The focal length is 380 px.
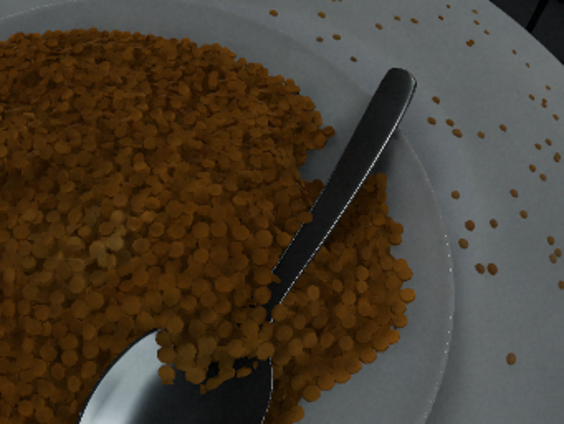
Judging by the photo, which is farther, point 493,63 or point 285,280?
point 493,63

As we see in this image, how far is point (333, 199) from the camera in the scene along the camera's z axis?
3.76 inches

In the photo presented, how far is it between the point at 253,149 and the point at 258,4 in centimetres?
11.1

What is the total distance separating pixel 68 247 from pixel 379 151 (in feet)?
0.28

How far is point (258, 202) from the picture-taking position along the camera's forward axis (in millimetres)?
93

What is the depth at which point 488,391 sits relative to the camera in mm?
100

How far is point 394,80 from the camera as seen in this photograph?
12.2 centimetres

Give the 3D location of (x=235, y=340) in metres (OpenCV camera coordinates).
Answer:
(-0.009, 0.027, 0.077)

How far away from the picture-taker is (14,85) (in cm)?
9.4

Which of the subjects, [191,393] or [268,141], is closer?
[191,393]

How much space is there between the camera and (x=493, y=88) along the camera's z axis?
18.7 centimetres

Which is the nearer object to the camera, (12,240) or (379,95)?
(12,240)

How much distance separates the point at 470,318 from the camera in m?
0.11

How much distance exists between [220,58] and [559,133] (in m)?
0.20

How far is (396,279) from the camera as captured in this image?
0.313ft

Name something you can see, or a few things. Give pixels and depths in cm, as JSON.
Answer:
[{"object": "white plate", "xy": [336, 88], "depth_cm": 12.3}]

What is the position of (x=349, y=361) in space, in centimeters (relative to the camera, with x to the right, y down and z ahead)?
(1.7, 3.5, 8.5)

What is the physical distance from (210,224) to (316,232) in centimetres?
2.5
